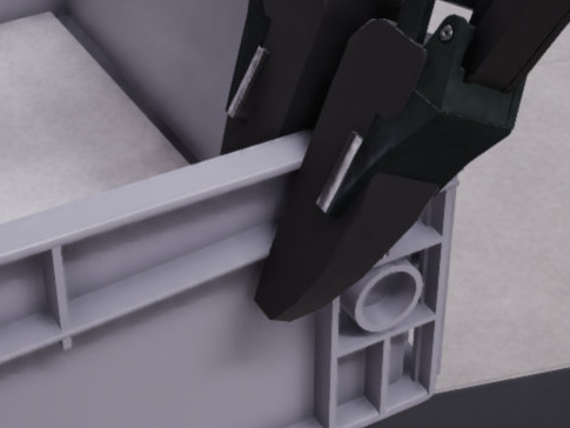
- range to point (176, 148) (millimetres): 547
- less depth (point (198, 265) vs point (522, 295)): point (198, 265)
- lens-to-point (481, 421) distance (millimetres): 1122
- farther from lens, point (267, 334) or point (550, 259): point (550, 259)
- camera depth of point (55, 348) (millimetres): 360
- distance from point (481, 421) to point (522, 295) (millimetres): 549
